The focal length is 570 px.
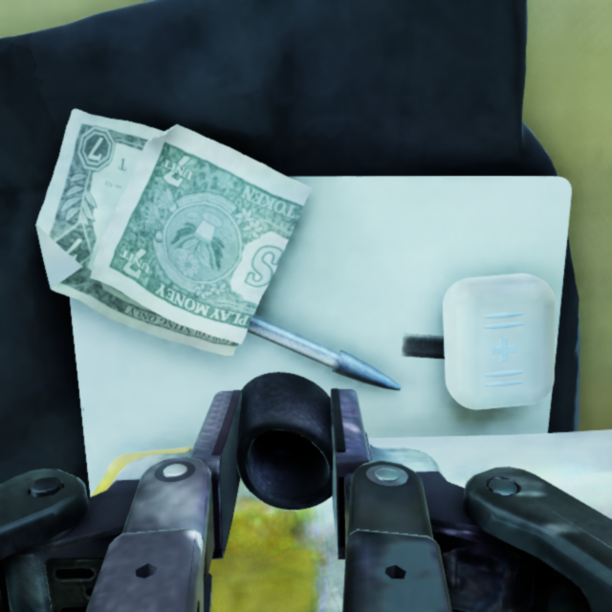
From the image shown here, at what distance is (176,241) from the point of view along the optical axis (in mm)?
212

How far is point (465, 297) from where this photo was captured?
0.694ft

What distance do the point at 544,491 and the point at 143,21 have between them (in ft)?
0.643

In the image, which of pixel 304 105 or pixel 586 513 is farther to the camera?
pixel 304 105

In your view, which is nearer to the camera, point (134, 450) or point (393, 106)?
point (393, 106)

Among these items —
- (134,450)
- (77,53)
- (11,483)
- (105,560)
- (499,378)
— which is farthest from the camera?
(134,450)

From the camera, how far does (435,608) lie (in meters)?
0.061

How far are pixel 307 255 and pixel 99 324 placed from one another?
0.286 feet

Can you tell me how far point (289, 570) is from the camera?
189 millimetres

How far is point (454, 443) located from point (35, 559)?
16.3 cm

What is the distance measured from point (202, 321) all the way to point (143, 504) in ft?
0.424

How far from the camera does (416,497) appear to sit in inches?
3.50

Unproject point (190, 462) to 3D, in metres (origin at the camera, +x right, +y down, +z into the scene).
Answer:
(-0.020, 0.027, 0.099)

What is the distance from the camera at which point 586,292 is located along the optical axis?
0.841 ft

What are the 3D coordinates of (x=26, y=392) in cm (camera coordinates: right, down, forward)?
(-11.4, 3.5, 23.2)

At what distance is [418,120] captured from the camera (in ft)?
0.712

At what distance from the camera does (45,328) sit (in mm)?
230
